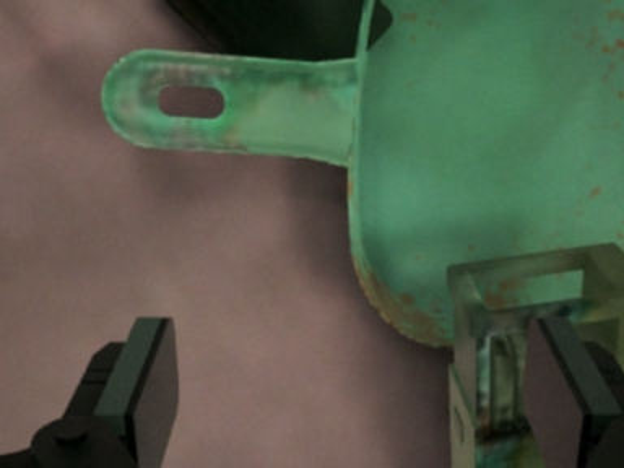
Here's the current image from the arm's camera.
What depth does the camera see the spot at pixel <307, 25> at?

Looks like 0.281 m.

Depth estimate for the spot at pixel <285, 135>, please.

Approximately 0.271 m.

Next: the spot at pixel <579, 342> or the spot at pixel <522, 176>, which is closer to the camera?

The nearer one is the spot at pixel <579, 342>.

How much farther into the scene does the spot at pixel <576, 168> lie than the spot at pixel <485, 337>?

That's about 0.057 m.

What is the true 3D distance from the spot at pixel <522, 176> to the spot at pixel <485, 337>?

About 0.080 m.

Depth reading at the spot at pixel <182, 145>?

That's 0.260 m.

